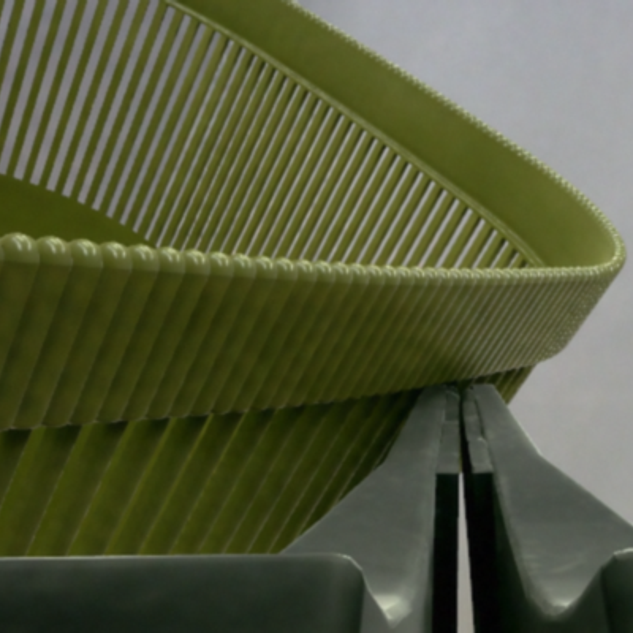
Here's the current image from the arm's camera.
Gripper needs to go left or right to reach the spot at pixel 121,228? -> left
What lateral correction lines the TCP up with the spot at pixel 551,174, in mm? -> right by 28 mm
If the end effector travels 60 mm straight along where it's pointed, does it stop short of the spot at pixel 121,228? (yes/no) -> yes
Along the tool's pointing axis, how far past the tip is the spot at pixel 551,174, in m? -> 0.093 m
